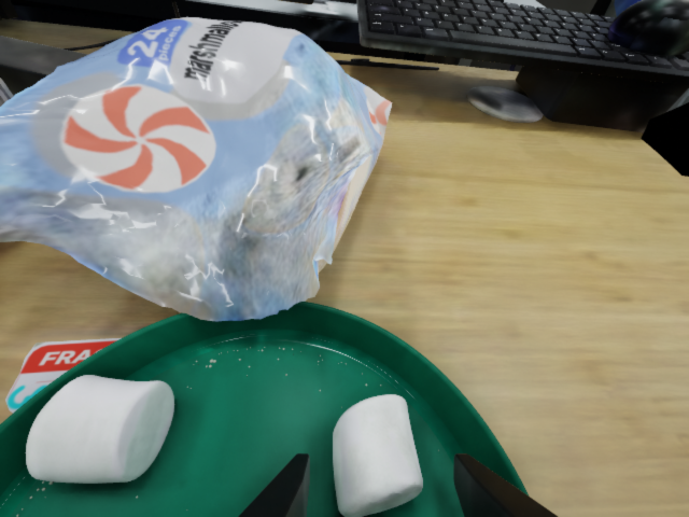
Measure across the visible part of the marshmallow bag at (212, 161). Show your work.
Physical size: about 13.3 cm
Edges: (28, 87), (350, 217)
Apparent size = sqrt((350 - 28)^2 + (217 - 87)^2) = 347 px
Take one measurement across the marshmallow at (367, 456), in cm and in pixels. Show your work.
Physical size: about 2.9 cm
Edges: (332, 464), (415, 446)
Apparent size = sqrt((415 - 332)^2 + (464 - 446)^2) = 85 px
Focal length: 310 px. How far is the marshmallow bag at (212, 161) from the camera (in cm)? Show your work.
Distance from the camera = focal length * physical size / apparent size = 310 * 13.3 / 347 = 11.9 cm
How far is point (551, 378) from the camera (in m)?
0.15
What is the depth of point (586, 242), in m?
0.22
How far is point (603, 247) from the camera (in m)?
0.22
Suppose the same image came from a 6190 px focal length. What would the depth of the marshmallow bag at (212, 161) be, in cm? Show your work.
Distance from the camera = focal length * physical size / apparent size = 6190 * 13.3 / 347 = 237.3 cm
